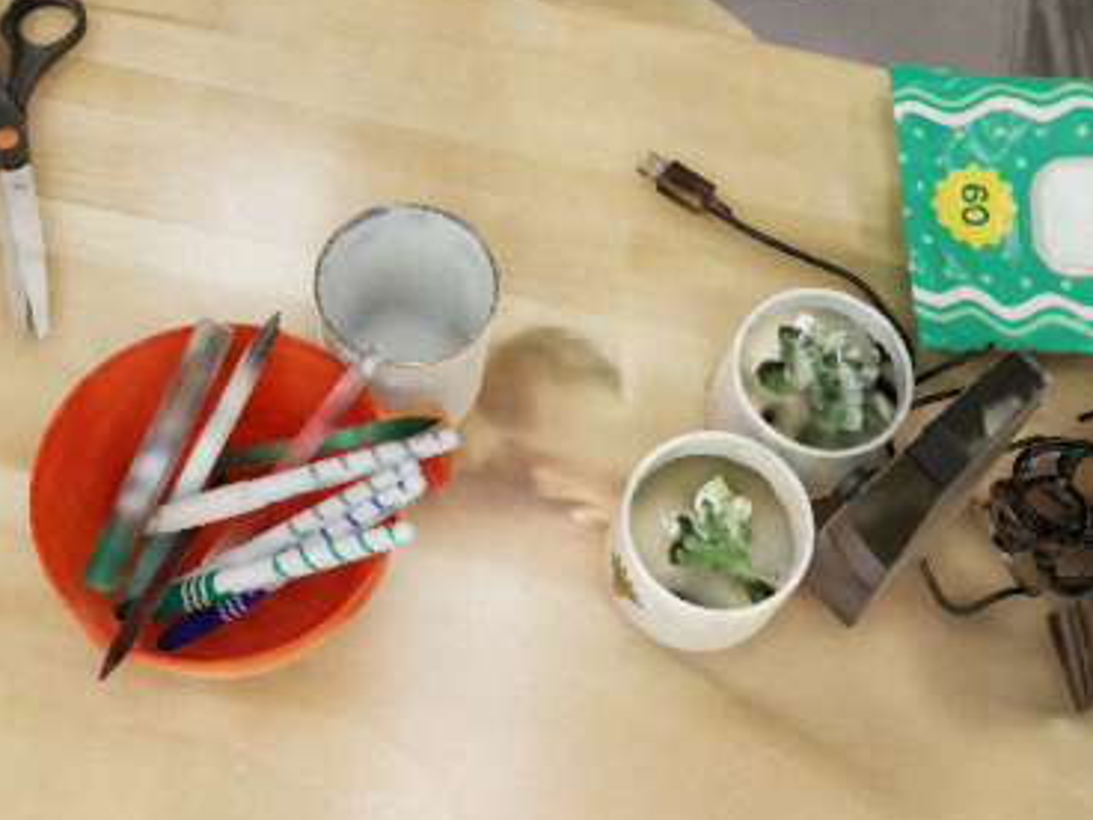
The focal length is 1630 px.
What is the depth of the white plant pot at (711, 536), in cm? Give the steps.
Physical size ≈ 9.4 cm
Opposite edges: (658, 641), (758, 442)
Size in the image = √((758 − 658)² + (641 − 442)²) = 223 px
Depth = focal length × physical size ÷ size in the image = 1630 × 9.4 ÷ 223 = 68.7 cm
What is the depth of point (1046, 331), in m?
0.776
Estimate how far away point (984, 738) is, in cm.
70.4
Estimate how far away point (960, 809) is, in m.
0.689
